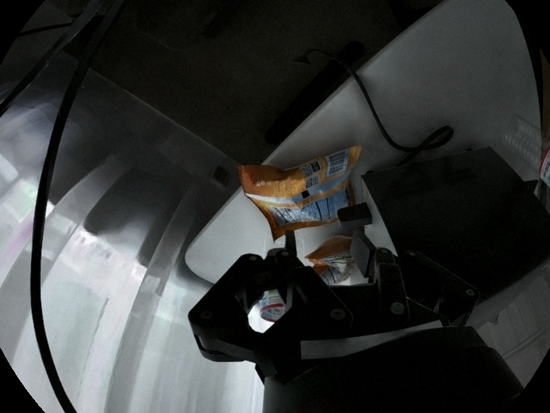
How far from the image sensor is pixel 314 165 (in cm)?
21.9

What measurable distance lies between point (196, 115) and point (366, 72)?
0.934 metres

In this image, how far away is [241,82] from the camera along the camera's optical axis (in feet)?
2.704

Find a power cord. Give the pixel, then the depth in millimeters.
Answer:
(423,145), 207 millimeters

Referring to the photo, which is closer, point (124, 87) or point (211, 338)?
point (211, 338)

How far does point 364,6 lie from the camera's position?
1.826ft

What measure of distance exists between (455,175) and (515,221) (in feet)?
0.302

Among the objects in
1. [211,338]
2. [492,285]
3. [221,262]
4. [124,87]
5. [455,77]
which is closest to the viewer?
[211,338]

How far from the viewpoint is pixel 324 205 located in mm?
267

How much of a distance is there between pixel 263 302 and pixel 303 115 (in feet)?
2.807

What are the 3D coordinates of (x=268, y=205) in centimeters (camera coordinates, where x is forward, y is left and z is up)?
(27.2, 0.8, 0.1)

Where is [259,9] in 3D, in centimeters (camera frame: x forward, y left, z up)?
(60.5, 6.3, 80.3)

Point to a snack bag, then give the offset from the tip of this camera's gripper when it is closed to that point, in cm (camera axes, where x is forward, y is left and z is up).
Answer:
(301, 196), offset (7.7, 0.7, 3.9)

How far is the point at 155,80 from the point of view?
31.16 inches

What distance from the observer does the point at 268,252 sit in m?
0.133

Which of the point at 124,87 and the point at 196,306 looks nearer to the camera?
the point at 196,306

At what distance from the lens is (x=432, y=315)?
6.5 cm

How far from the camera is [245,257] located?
4.56 inches

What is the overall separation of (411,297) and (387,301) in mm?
56
